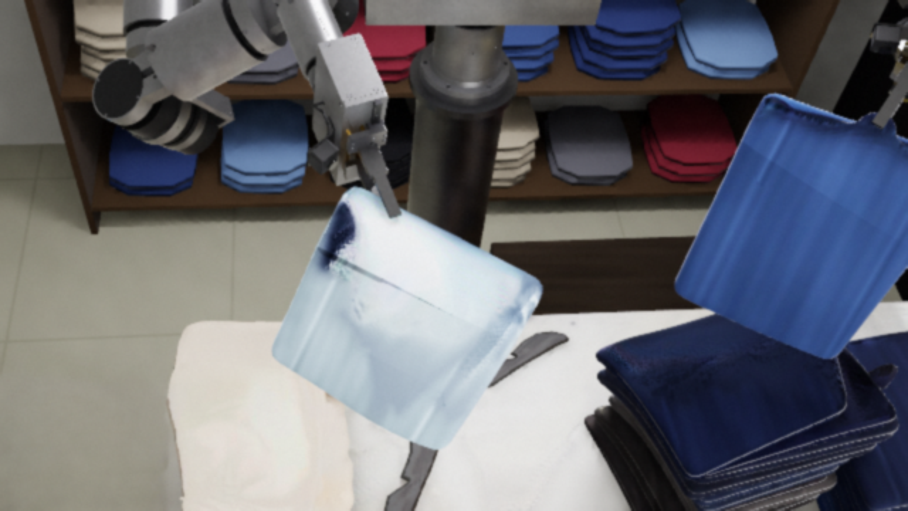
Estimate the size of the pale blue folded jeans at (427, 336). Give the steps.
True size ~ 19.7 cm
Opposite edges: (305, 272), (496, 372)
Size in the image = sqrt((496 - 305)**2 + (372 - 272)**2) = 216 px
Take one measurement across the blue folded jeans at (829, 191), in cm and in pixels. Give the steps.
True size ~ 23.9 cm
Opposite edges: (763, 333), (865, 115)
Size in the image = sqrt((865 - 763)**2 + (333 - 115)**2) = 241 px
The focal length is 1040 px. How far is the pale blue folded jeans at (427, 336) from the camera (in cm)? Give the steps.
Distance = focal length * true size / size in the image = 1040 * 19.7 / 216 = 94.9 cm
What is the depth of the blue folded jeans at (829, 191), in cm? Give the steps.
Distance = focal length * true size / size in the image = 1040 * 23.9 / 241 = 103.1 cm
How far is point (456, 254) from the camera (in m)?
0.96
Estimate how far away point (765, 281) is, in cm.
104.8
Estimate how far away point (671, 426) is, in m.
1.10
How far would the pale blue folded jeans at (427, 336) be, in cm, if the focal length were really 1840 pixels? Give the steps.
Distance = focal length * true size / size in the image = 1840 * 19.7 / 216 = 167.8 cm
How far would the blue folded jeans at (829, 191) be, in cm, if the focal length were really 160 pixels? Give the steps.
Distance = focal length * true size / size in the image = 160 * 23.9 / 241 = 15.9 cm
